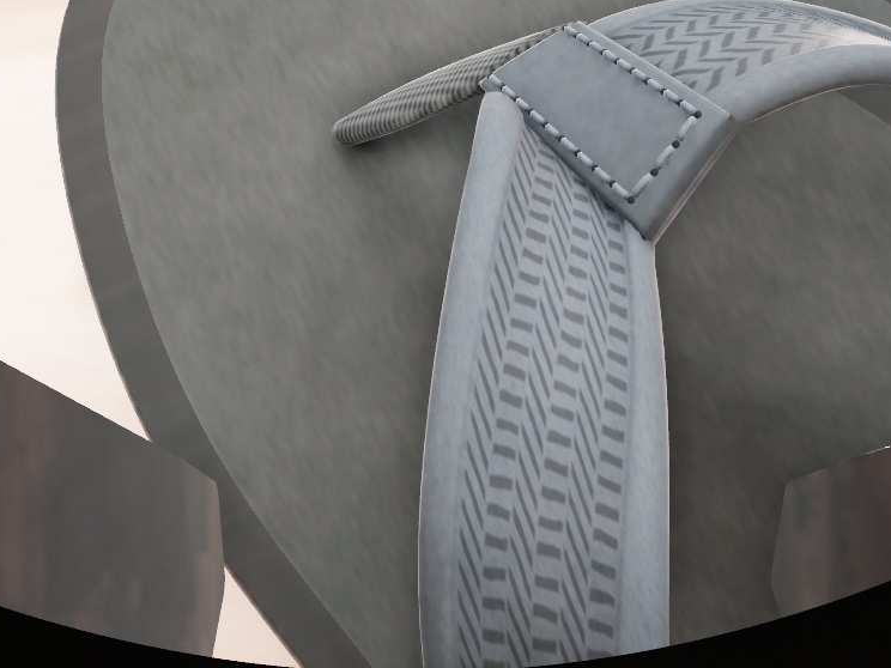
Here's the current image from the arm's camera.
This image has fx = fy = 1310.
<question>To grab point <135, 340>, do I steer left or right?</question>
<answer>left</answer>
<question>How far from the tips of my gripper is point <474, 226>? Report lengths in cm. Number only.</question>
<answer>4</answer>
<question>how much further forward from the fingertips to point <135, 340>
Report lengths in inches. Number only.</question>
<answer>2</answer>
